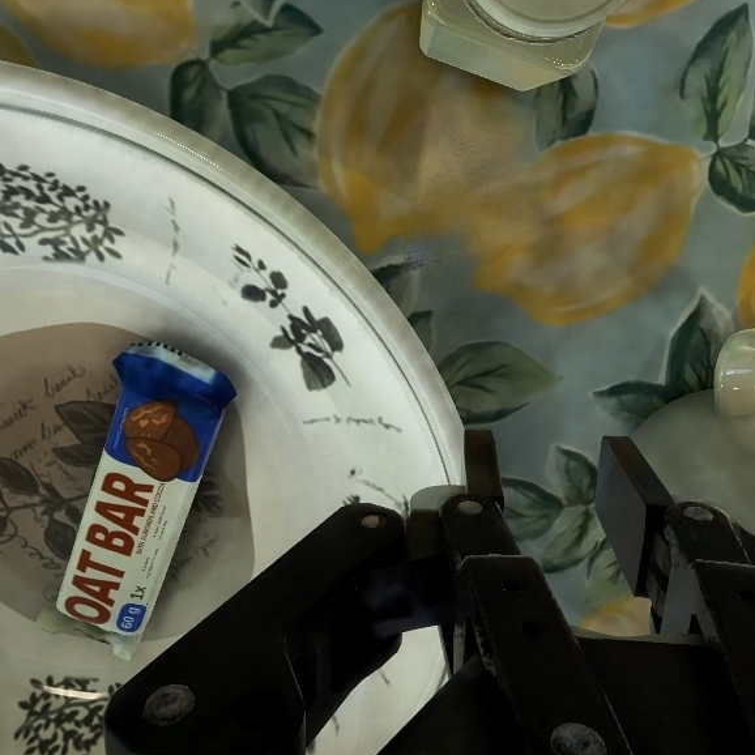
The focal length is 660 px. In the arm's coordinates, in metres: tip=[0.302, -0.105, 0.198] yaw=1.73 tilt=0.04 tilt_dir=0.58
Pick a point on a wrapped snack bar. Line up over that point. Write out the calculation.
Wrapped snack bar: pixel (162, 448)
Where the gripper would land: (500, 346)
Gap right in the picture ≈ -0.126 m
Gap up in the picture ≈ -0.034 m
Picture right, in the arm's axes = (cos(yaw), sin(yaw)) = (cos(1.73), sin(1.73)) = (-0.159, 0.987)
Picture up, in the arm's axes = (-sin(yaw), cos(yaw)) = (-0.987, -0.159)
Move = gap right · picture right + gap up · picture up = -0.126 · (-0.159, 0.987) + (-0.034) · (-0.987, -0.159) = (0.054, -0.119) m
New position = tip + move = (0.302, -0.105) + (0.054, -0.119) = (0.356, -0.224) m
Distance to move = √(0.054² + (-0.119)²) = 0.131 m
Lined up to begin with (within 0.02 m)? 0.131 ≥ 0.02, so no
